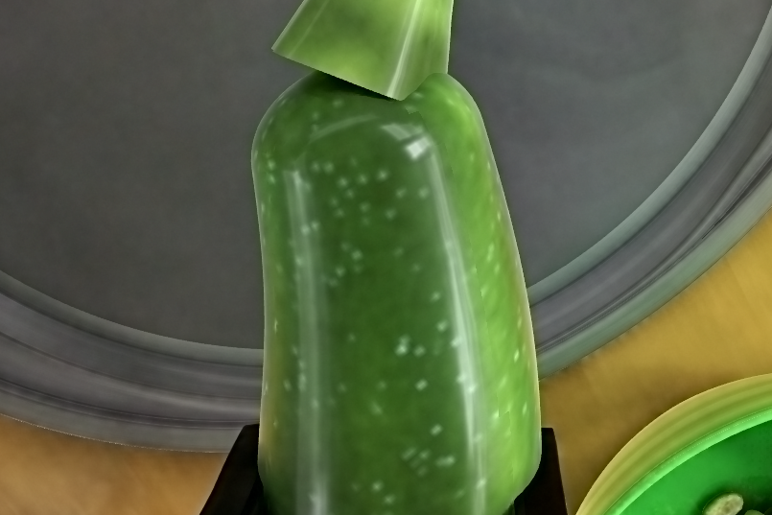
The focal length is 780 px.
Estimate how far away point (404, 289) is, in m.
0.10
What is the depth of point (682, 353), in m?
0.24
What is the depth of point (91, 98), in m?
0.22
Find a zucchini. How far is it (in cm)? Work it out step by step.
Pixel: (383, 328)
Opposite edges: (262, 270), (521, 266)
Span in the image = √((521 − 262)² + (270 − 266)²) = 259 px
Real span ≈ 3.7 cm
Distance from the camera = focal length × real span ÷ span in the image = 780 × 3.7 ÷ 259 = 11.1 cm
